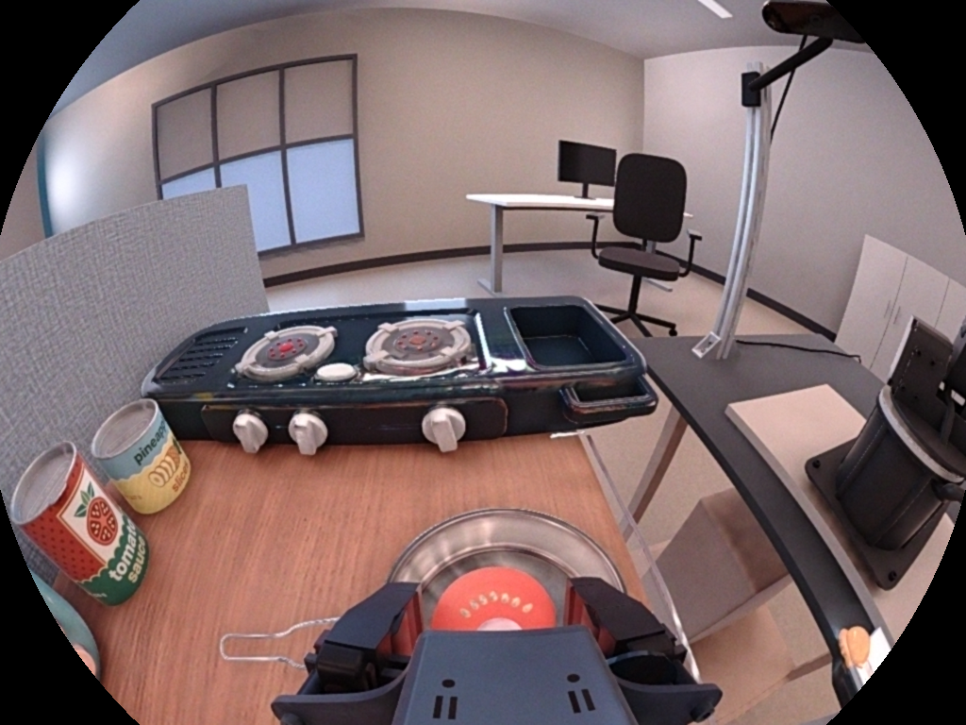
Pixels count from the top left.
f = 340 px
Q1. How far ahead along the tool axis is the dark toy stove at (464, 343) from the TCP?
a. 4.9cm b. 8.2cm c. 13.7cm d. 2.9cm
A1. c. 13.7cm

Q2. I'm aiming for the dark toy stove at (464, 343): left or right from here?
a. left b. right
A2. a. left

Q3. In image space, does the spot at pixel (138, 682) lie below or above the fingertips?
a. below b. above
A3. a. below

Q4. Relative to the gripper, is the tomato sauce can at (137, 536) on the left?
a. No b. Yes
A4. b. Yes

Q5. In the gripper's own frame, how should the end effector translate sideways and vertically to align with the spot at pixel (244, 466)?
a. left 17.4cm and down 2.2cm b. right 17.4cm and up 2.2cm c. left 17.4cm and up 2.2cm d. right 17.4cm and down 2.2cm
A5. c. left 17.4cm and up 2.2cm

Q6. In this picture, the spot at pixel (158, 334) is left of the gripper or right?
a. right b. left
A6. b. left

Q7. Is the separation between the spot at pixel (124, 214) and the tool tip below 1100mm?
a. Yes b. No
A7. a. Yes

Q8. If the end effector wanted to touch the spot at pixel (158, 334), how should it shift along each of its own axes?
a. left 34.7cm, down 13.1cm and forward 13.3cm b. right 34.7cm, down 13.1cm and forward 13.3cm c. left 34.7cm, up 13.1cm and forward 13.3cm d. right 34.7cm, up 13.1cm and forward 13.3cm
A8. c. left 34.7cm, up 13.1cm and forward 13.3cm

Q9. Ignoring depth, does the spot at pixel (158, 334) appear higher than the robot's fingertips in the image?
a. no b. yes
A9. b. yes

